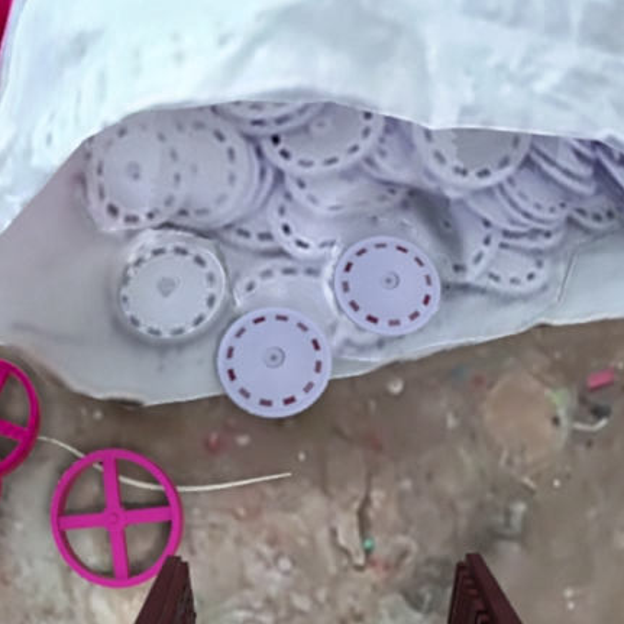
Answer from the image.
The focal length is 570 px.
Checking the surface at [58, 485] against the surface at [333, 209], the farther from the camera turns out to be the surface at [333, 209].
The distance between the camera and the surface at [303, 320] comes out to 26 cm.
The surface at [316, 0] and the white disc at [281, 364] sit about 16 cm from each other.
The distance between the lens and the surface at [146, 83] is 11 cm.
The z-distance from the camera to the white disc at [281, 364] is 25 cm.
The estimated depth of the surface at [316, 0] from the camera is 13 cm.
